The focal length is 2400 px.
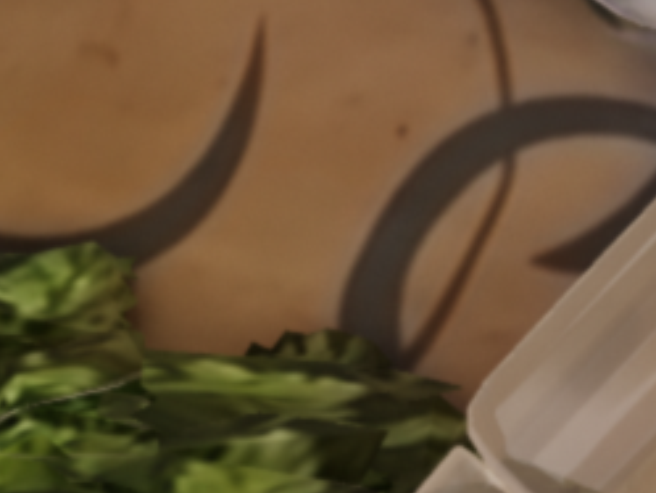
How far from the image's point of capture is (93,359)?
476 mm

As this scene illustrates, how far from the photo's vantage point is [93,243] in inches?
19.83

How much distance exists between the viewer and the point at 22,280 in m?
0.498

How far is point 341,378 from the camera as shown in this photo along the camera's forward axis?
0.469m

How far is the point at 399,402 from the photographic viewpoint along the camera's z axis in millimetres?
467
